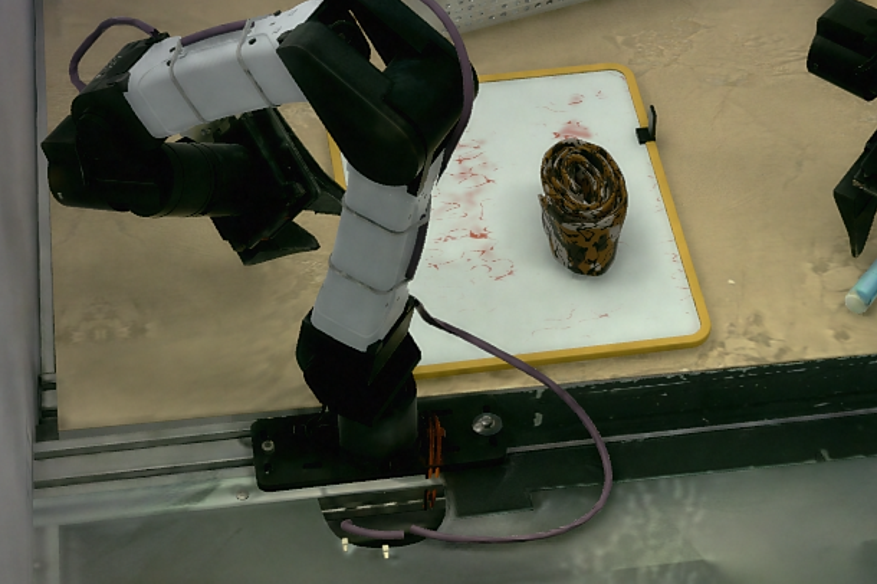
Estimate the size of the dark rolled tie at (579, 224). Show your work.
Physical size ≈ 11.4 cm
Endpoints: (575, 273), (588, 142)
Apparent size = √((588 − 575)² + (273 − 142)²) = 132 px
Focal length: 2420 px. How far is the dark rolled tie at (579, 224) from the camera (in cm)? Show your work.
Distance from the camera = focal length × physical size / apparent size = 2420 × 11.4 / 132 = 209.0 cm
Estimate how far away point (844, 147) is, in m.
2.206
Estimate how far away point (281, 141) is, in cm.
190.9
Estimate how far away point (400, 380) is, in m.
1.877
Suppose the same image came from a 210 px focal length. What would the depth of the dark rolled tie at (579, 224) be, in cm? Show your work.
Distance from the camera = focal length × physical size / apparent size = 210 × 11.4 / 132 = 18.1 cm
